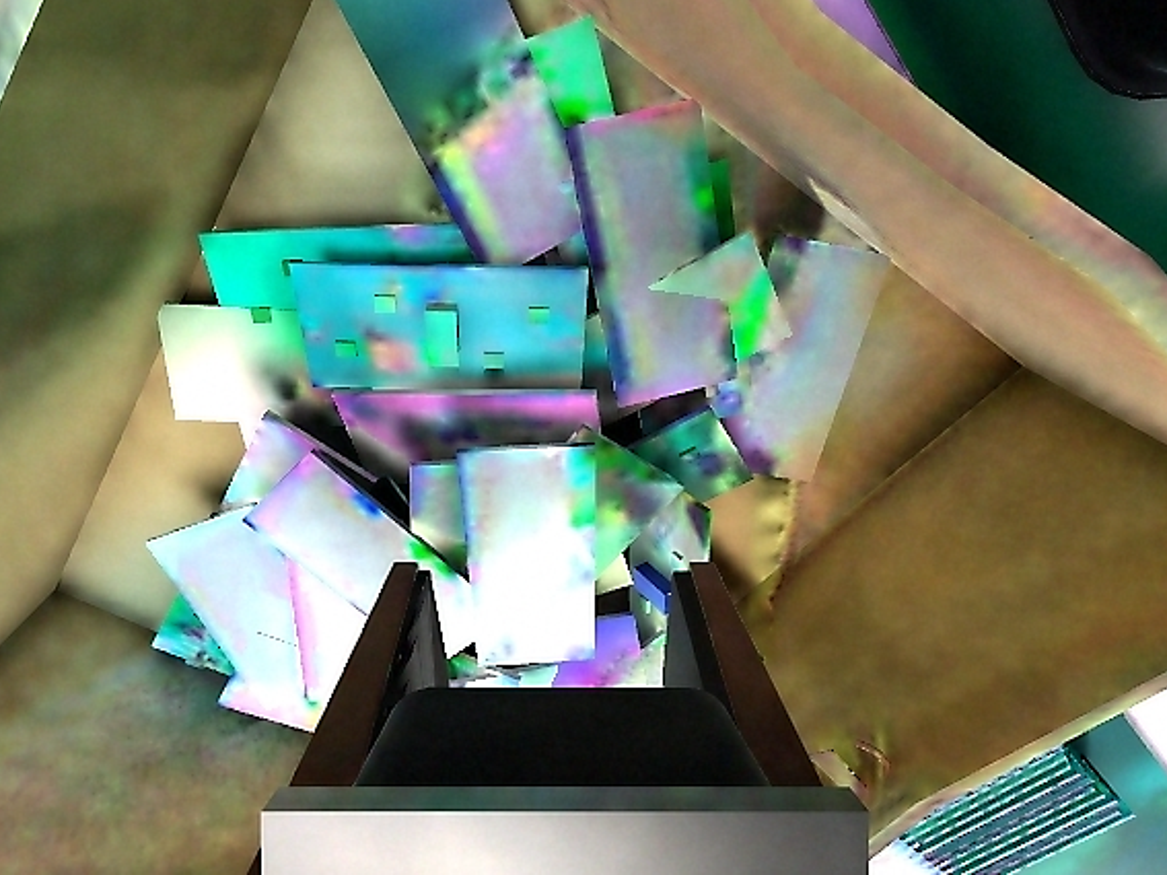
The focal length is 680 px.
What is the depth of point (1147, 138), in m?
0.152
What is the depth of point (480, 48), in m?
0.123
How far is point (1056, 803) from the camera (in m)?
0.230
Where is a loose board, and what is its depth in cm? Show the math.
Pixel: (527, 519)
Endpoints: (467, 557), (594, 550)
Apparent size = sqrt((594 - 467)^2 + (557 - 550)^2) = 127 px
Real size ≈ 2.7 cm
Distance from the camera = focal length * real size / apparent size = 680 * 2.7 / 127 = 14.5 cm
